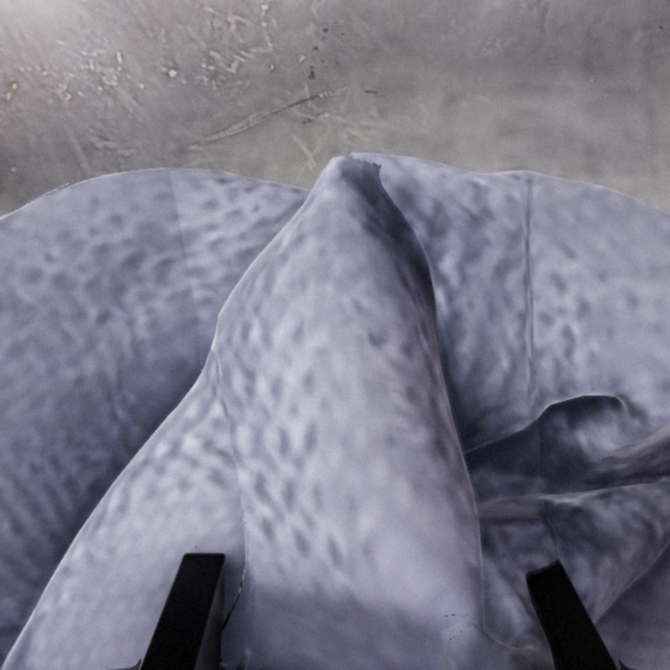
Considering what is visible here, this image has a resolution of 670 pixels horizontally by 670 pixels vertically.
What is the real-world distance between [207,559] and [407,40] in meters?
0.257

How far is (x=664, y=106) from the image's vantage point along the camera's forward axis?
320 millimetres

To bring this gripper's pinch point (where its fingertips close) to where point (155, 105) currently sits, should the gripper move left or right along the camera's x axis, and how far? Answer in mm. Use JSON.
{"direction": "left", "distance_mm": 85}

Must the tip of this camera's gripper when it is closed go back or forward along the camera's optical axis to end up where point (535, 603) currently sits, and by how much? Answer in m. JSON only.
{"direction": "back", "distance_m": 0.019}

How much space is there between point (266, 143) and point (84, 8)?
0.093m

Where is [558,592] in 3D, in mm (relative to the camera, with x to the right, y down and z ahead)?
(34, 39, 112)

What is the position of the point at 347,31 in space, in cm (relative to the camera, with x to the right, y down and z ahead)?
(0.5, -12.8, 31.0)

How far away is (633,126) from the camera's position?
1.069ft

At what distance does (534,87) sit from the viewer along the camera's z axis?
32.0cm

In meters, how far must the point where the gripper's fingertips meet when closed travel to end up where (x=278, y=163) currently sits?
0.247

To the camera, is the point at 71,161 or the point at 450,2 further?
the point at 71,161

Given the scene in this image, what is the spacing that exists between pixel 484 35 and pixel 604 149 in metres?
0.076

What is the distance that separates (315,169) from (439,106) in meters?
0.062

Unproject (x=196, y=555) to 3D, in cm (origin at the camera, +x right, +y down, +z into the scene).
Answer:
(-2.3, 3.6, 12.1)

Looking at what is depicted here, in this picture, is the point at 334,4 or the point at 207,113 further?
the point at 207,113

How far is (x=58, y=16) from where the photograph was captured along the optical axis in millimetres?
306

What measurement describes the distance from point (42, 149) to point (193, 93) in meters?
0.074

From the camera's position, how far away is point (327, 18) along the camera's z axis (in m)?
0.308

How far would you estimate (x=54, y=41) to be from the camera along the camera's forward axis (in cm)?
31.1

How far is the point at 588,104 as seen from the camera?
32.2 centimetres

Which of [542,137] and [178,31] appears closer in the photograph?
[178,31]

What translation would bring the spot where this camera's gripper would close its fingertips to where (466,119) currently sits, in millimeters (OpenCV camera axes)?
(53, -142, 200)

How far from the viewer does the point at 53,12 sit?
1.002ft

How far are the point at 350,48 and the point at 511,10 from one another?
0.069m

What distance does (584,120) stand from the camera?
326 millimetres
